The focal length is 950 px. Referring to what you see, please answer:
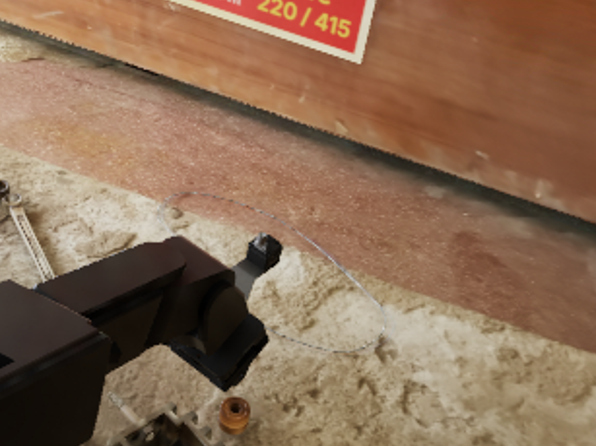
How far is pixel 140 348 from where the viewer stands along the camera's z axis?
2.436 ft

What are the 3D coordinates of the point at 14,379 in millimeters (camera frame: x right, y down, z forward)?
(-163, 89, 550)

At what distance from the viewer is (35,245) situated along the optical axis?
1197 millimetres

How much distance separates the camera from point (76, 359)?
1.936ft

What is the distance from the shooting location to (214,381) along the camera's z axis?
2.904ft

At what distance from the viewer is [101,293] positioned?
2.219ft

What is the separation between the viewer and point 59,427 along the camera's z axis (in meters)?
0.602

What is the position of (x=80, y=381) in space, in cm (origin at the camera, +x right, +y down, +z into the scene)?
(-13.7, 9.9, 60.4)

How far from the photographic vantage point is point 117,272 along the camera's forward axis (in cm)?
70.9

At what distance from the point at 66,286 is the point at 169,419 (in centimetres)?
36.4

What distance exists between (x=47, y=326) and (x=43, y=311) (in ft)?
0.066

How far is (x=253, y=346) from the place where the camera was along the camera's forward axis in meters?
0.906
